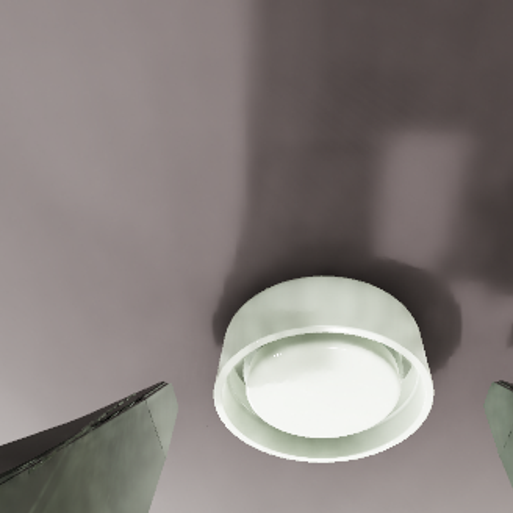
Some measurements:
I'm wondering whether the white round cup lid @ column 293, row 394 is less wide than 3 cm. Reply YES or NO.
NO
